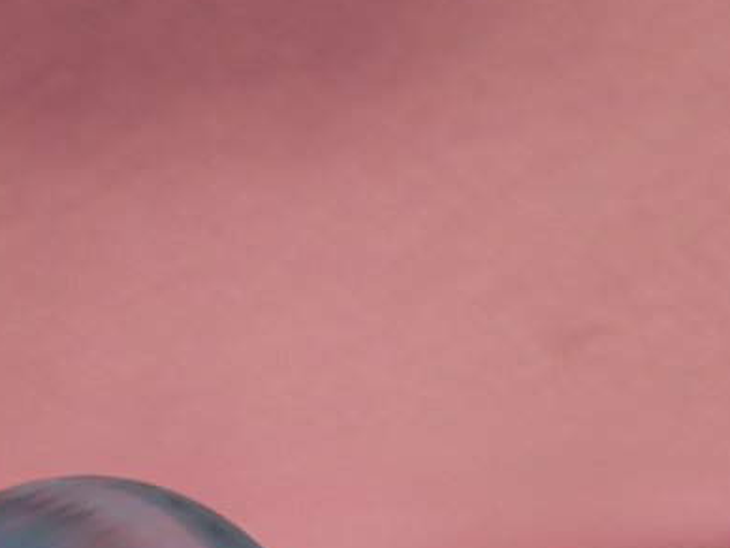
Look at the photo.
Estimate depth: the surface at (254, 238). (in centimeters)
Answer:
about 18 cm
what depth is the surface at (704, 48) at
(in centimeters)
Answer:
about 17 cm
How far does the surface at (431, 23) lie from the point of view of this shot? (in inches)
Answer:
about 6 in
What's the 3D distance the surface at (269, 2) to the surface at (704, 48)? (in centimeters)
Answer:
about 5 cm
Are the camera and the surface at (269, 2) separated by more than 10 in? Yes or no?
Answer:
no
